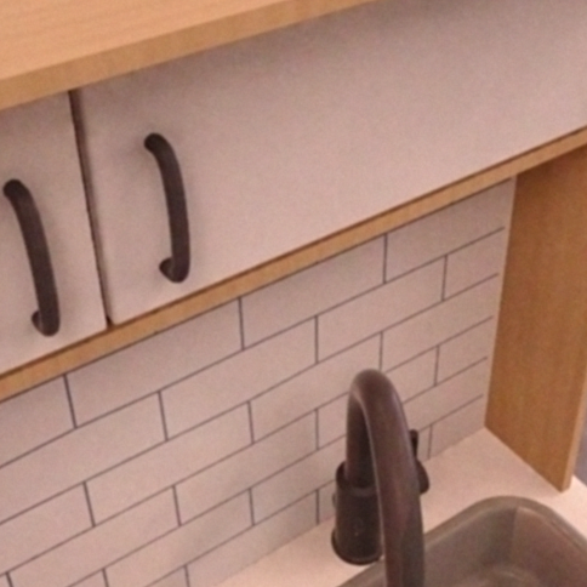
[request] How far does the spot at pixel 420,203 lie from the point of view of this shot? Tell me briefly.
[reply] It's about 17.5 inches away.
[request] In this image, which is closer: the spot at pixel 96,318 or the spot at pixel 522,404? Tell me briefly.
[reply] The spot at pixel 96,318.
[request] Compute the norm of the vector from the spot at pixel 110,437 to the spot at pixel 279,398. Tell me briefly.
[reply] I get 4.3 inches.
